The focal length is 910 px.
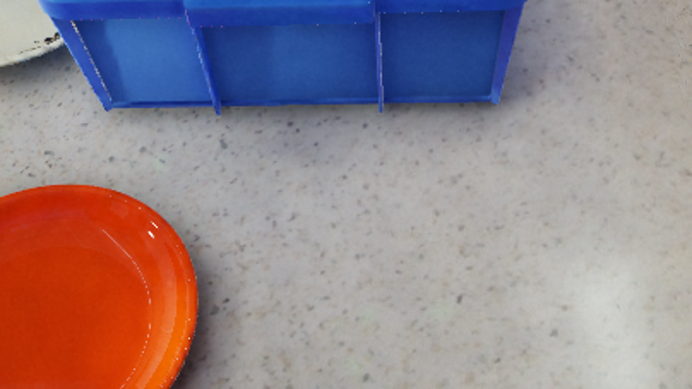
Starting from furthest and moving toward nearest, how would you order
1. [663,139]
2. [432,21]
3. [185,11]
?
[663,139], [432,21], [185,11]

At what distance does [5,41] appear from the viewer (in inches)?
21.55

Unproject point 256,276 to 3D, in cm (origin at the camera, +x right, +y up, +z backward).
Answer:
(-4.4, -4.0, -45.1)

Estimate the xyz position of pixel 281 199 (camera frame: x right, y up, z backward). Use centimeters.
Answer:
(-3.4, -0.3, -47.6)

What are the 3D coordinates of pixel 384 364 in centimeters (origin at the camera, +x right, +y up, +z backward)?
(1.8, -7.8, -42.1)

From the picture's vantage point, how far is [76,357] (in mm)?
426

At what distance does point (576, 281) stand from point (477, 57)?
126mm

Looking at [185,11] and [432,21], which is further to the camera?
[432,21]

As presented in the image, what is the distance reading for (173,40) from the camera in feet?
1.532

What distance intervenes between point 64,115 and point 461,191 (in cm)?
22.9

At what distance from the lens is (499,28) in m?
0.454

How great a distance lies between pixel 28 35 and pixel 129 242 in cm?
17.4

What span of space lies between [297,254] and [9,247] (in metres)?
0.145

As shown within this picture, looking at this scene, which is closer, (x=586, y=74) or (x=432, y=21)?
(x=432, y=21)

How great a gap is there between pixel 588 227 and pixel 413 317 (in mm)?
102

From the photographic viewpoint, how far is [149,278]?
446 millimetres

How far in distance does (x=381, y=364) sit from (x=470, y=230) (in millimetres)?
85

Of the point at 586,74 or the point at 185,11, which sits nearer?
the point at 185,11

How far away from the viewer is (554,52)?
525 millimetres

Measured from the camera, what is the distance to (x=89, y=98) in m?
0.524

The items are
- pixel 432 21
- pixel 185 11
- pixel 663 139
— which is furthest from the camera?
pixel 663 139

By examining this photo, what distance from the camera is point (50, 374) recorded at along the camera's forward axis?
42.2 centimetres

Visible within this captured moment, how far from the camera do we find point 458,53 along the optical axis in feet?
1.544
